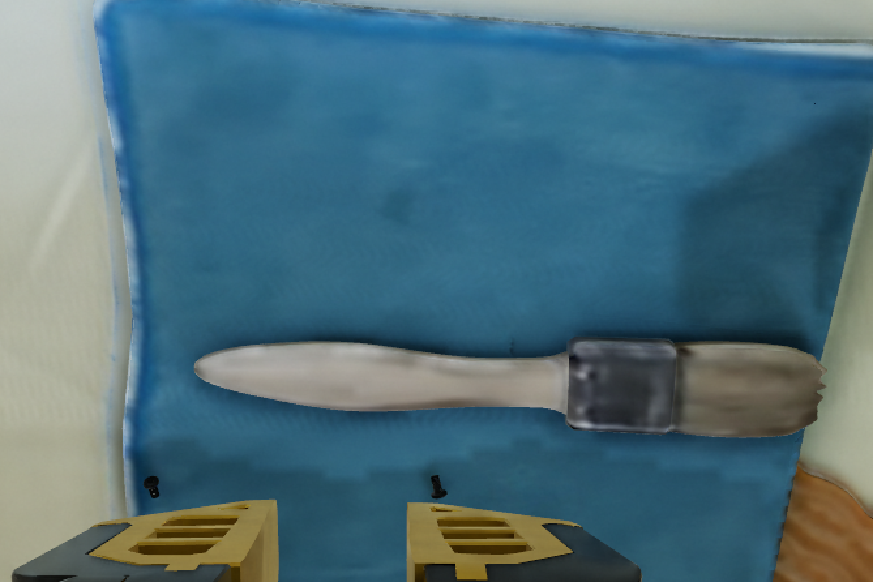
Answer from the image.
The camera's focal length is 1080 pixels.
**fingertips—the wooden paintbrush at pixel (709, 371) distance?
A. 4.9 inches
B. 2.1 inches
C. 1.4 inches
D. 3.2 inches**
A. 4.9 inches

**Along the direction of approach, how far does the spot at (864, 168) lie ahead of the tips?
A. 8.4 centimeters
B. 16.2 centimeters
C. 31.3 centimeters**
A. 8.4 centimeters

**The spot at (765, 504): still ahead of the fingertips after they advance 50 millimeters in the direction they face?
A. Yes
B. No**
A. Yes

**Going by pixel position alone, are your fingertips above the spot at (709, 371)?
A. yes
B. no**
B. no

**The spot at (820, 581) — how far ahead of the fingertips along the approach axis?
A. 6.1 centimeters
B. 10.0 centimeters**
B. 10.0 centimeters

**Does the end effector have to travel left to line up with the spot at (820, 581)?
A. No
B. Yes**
A. No

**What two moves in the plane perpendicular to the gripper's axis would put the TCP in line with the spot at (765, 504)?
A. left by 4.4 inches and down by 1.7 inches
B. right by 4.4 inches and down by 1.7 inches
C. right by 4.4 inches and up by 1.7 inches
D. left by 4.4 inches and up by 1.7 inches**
B. right by 4.4 inches and down by 1.7 inches

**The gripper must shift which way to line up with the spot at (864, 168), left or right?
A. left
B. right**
B. right

